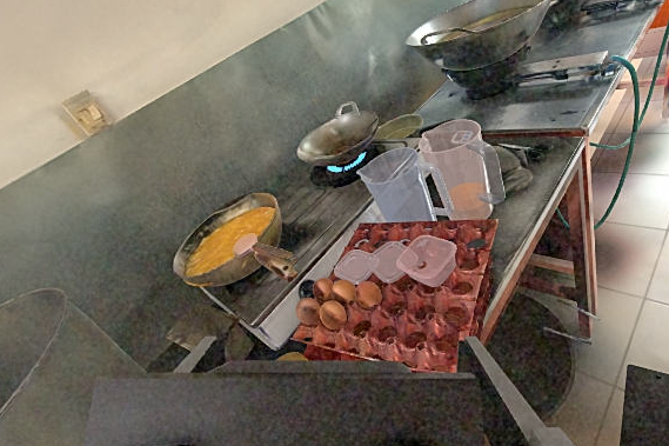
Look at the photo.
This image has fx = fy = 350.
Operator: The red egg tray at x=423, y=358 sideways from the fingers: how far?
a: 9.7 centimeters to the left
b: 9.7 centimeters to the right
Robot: b: 9.7 centimeters to the right
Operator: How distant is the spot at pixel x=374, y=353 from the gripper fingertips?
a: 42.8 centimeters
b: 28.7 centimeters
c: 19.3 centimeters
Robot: a: 42.8 centimeters
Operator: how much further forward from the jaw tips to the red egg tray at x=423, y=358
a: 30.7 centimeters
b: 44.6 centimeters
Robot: a: 30.7 centimeters
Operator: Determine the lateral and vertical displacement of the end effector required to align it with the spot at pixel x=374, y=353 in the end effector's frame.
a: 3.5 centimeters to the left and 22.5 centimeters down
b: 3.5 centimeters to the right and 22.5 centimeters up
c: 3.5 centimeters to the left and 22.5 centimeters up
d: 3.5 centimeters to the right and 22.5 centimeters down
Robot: d: 3.5 centimeters to the right and 22.5 centimeters down
